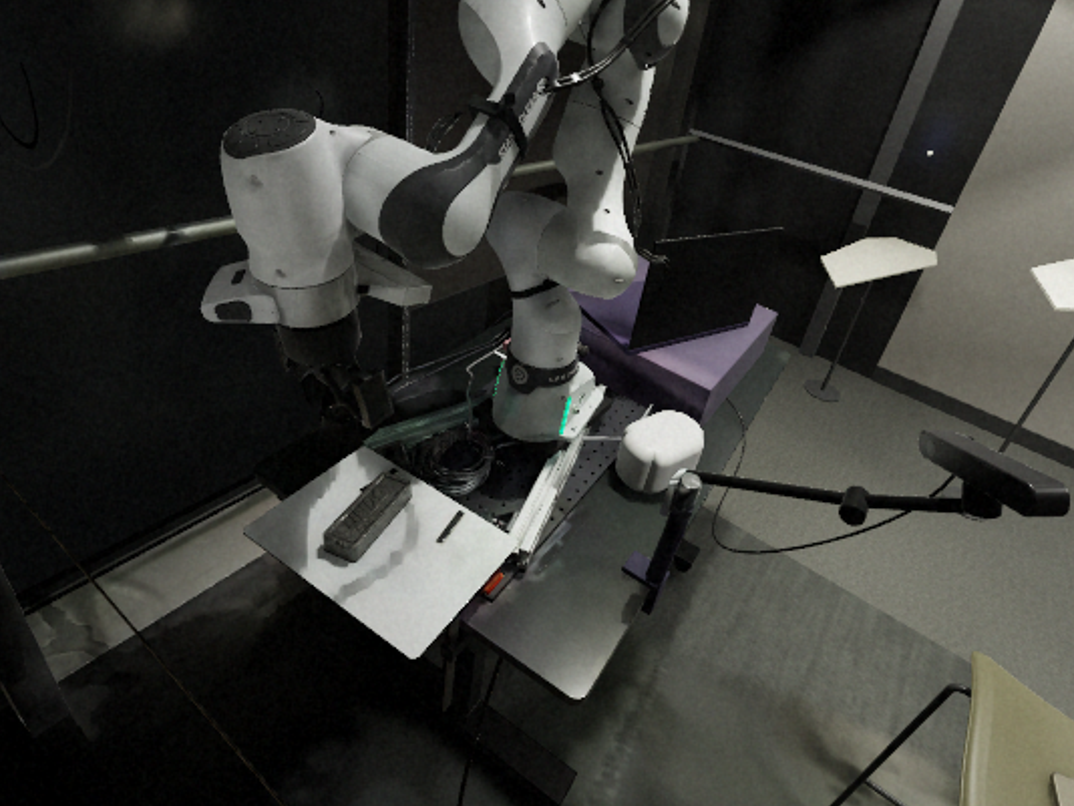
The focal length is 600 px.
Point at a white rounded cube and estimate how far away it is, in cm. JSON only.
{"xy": [676, 449], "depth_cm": 100.8}
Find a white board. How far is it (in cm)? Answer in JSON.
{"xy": [403, 593], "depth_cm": 74.5}
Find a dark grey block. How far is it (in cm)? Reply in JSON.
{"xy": [381, 505], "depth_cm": 81.4}
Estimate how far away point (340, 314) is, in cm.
57.3
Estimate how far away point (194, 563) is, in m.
1.564
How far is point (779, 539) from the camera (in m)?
2.033
